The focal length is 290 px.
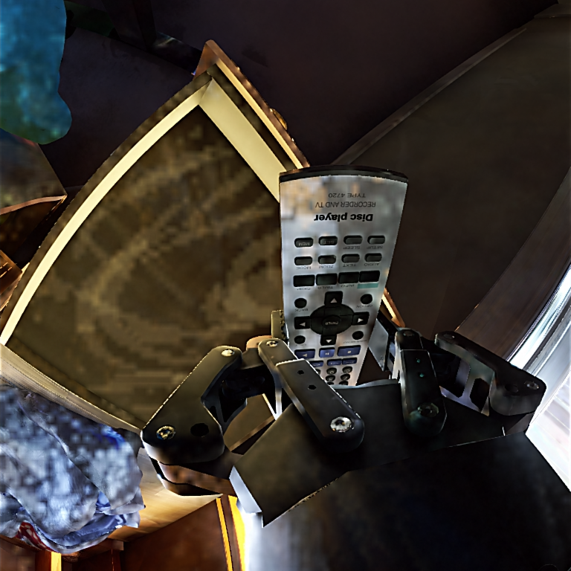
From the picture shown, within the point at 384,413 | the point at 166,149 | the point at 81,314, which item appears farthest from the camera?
the point at 81,314

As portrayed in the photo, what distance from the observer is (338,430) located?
67mm

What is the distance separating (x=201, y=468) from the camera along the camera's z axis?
2.71 inches

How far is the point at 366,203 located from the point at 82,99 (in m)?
0.963

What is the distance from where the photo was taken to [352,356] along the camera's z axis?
0.562 feet

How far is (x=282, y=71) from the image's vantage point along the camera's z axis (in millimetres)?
781

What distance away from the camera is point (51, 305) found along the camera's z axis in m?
0.297

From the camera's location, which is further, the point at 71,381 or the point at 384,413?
the point at 71,381

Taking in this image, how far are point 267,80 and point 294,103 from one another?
122 millimetres

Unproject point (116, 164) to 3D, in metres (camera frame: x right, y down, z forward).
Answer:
(-0.125, -0.089, 0.179)

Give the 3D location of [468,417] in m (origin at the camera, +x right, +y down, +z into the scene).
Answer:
(0.057, 0.041, 0.072)

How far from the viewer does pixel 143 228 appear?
309 mm

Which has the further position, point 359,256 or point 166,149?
point 166,149

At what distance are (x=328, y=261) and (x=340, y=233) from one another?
0.014m

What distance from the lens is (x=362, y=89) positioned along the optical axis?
0.892 metres

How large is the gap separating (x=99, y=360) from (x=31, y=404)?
0.216m

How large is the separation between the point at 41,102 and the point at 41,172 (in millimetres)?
183

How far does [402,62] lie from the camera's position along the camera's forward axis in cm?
88.3

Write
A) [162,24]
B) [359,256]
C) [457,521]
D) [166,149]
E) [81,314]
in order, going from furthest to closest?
1. [162,24]
2. [81,314]
3. [166,149]
4. [359,256]
5. [457,521]

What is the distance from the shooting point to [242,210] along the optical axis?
1.125 ft

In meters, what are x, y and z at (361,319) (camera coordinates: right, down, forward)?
(0.039, 0.017, 0.147)

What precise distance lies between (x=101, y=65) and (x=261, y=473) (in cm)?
102.8

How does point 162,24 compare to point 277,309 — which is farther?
point 162,24

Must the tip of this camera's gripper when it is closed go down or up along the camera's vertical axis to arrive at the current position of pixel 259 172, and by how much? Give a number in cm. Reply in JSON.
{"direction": "up", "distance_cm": 14.7}

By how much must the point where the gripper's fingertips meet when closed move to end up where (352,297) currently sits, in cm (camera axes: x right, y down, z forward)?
(0.9, -1.7, -3.3)

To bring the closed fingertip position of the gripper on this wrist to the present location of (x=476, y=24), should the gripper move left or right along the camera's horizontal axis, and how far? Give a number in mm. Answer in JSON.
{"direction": "right", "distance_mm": 984}

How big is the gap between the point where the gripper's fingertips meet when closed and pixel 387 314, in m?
0.196
